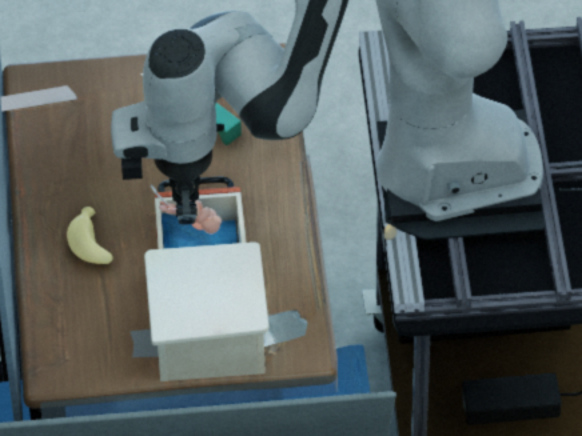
Q1. Find the distance between the yellow toy banana @ (78, 228) and the camera. [m] Use a full sentence.
A1. From the viewpoint of this photo, the yellow toy banana @ (78, 228) is 4.31 metres away.

Q2. Roughly how far is the yellow toy banana @ (78, 228) from the point at (398, 32) in the actual scene in m? Use a full sentence.
A2. The Euclidean distance from the yellow toy banana @ (78, 228) to the point at (398, 32) measures 0.51 metres.

Q3. what depth is the point at (293, 402) at
[m] Use a full sentence.
A3. The depth of the point at (293, 402) is 3.98 metres.

